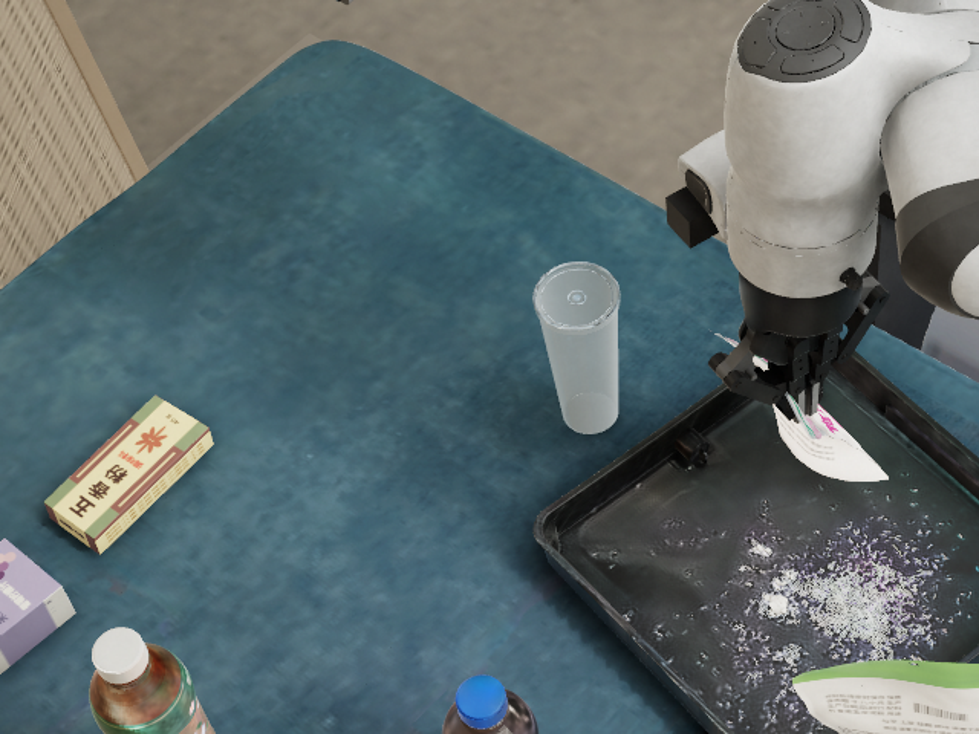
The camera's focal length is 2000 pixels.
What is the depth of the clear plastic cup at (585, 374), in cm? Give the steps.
Real span ≈ 4.6 cm
Opposite edges: (554, 379), (617, 371)
Span in pixels = sqrt((617 - 554)^2 + (379 - 371)^2) = 64 px
Distance from the camera = focal length * real span / span in pixels = 2000 * 4.6 / 64 = 143.8 cm
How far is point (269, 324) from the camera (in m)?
1.568
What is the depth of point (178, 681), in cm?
119.1
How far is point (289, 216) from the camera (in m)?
1.634
